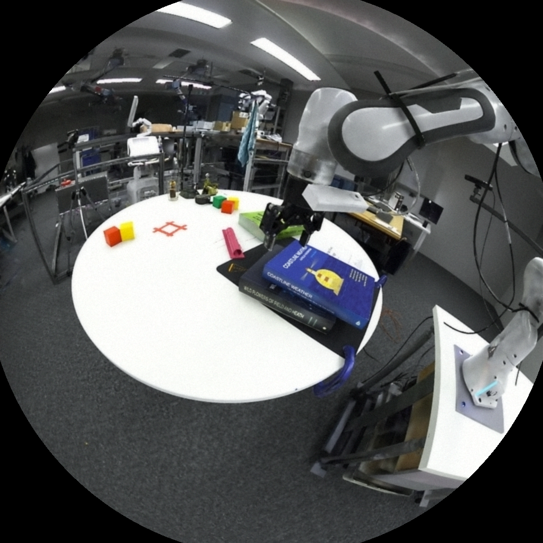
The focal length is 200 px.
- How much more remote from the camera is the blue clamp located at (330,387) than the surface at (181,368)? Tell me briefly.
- Looks like 0.053 m.
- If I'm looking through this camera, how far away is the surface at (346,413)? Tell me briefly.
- 0.798 m from the camera.
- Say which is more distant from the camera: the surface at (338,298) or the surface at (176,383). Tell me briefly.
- the surface at (338,298)
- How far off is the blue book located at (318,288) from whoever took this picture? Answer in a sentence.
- It's roughly 0.419 m from the lens.
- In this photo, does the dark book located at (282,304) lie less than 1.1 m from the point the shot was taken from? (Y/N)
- Y.
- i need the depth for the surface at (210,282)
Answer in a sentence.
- Its depth is about 0.492 m.
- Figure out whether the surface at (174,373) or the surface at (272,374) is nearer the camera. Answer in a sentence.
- The surface at (174,373) is nearer.
